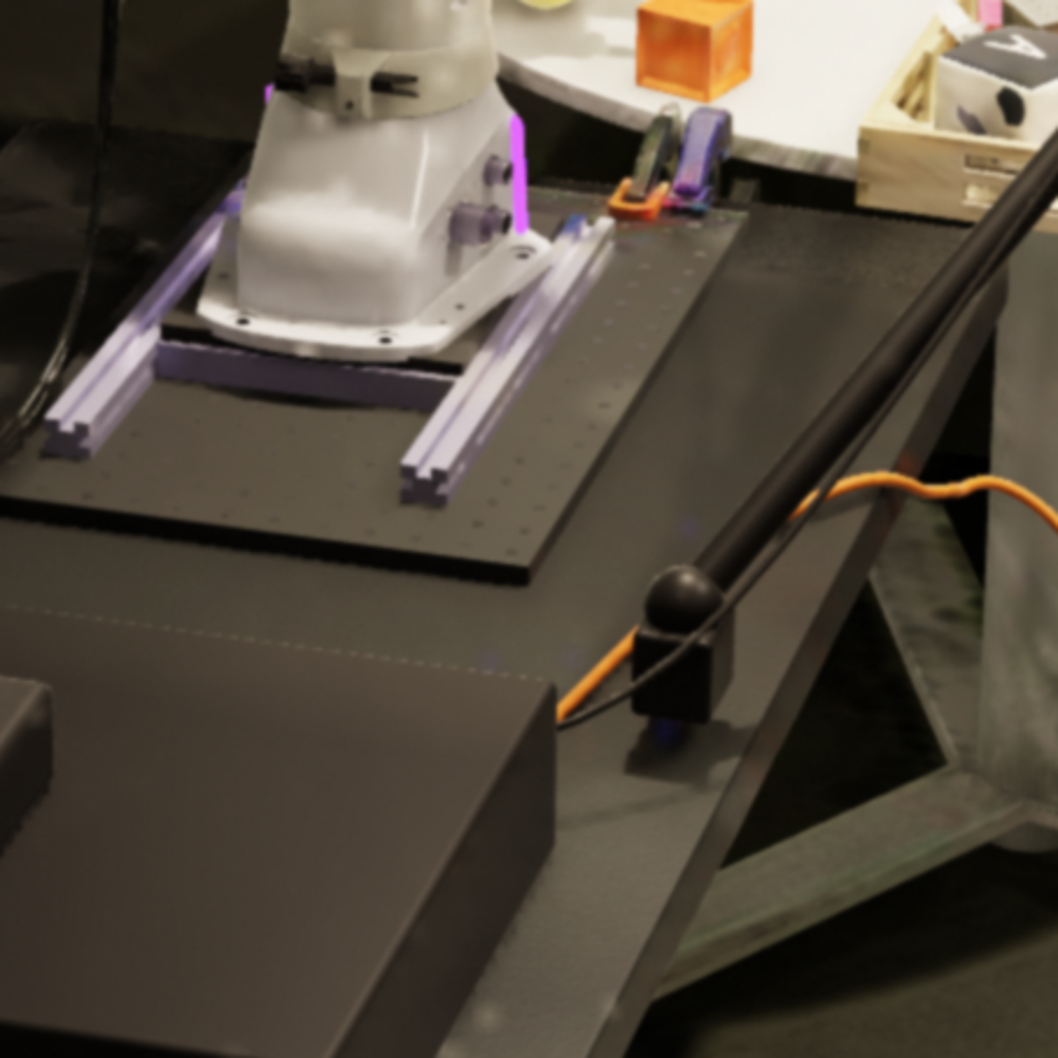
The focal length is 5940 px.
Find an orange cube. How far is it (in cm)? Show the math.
Pixel: (714, 38)
Edges: (636, 40), (752, 44)
Size in the image = √((752 − 636)² + (44 − 40)²) = 116 px
Real size ≈ 7.5 cm
Depth = focal length × real size / size in the image = 5940 × 7.5 / 116 = 384.1 cm
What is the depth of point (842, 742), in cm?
447.7
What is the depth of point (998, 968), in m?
4.19
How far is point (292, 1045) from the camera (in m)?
2.47
